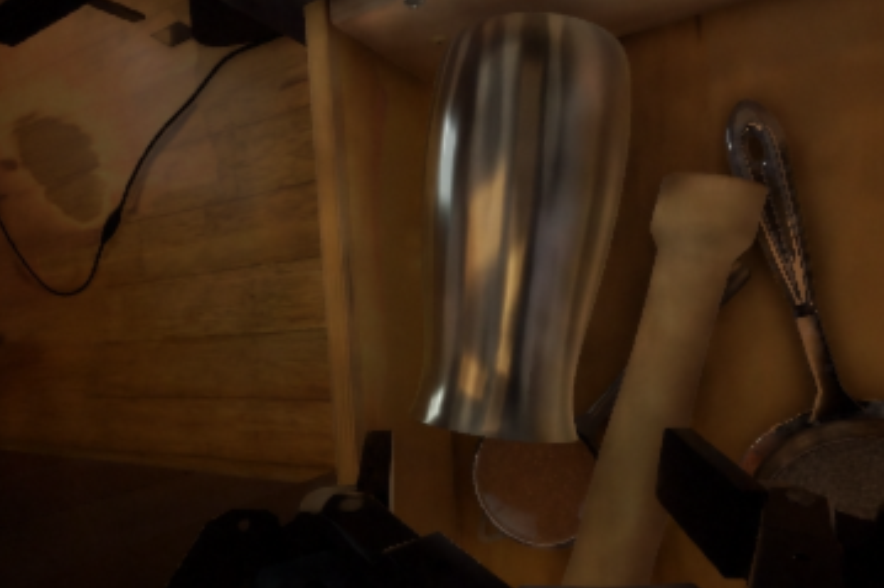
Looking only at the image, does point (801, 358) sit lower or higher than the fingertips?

higher

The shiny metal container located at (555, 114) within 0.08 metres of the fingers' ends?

no

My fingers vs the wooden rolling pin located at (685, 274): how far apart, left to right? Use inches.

right by 3.0 inches

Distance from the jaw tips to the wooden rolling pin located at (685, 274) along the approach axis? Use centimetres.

approx. 7.6 centimetres

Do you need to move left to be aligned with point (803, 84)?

no

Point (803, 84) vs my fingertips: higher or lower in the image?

higher

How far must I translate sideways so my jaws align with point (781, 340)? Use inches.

right by 4.9 inches

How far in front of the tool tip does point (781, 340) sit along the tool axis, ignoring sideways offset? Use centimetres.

approx. 8.5 centimetres

